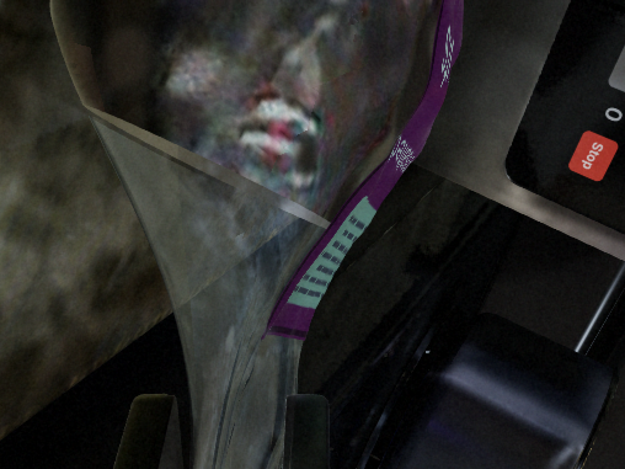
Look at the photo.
TCP lateral offset to the dark pot @ [503, 380]: 0.12 meters to the right
